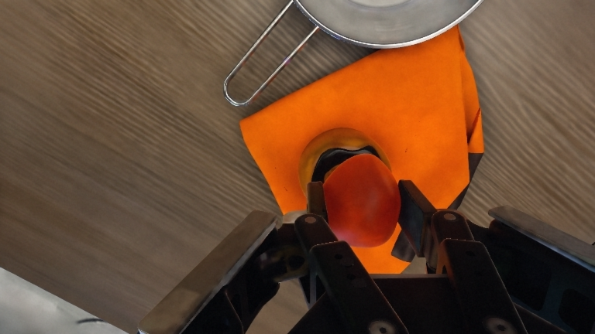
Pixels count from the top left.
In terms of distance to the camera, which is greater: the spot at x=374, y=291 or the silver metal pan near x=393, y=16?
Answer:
The silver metal pan near x=393, y=16.
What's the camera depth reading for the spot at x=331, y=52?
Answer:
214 mm.
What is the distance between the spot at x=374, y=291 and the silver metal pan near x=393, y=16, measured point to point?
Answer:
176 mm.
